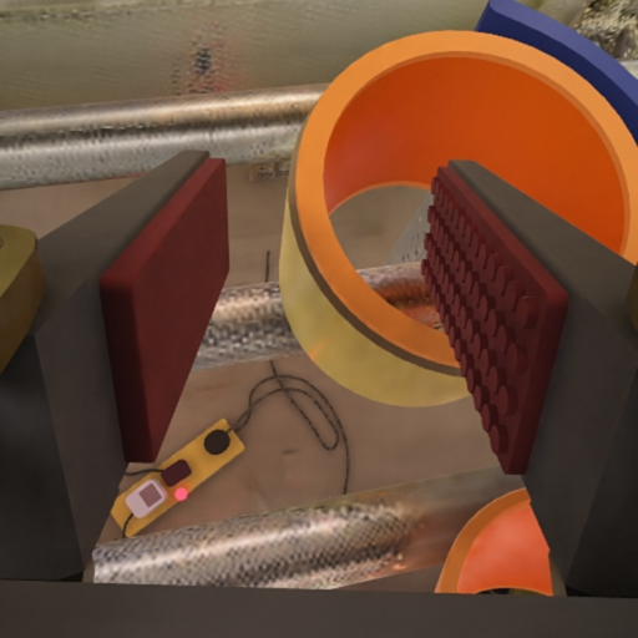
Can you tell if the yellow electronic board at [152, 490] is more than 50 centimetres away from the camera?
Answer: Yes.
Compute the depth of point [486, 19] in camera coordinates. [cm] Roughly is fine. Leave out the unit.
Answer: 14
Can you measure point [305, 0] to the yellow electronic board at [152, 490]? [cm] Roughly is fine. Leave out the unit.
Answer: 68
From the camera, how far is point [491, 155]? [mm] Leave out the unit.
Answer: 161
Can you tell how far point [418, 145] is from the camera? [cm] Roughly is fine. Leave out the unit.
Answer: 17
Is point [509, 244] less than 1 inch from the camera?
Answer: No.
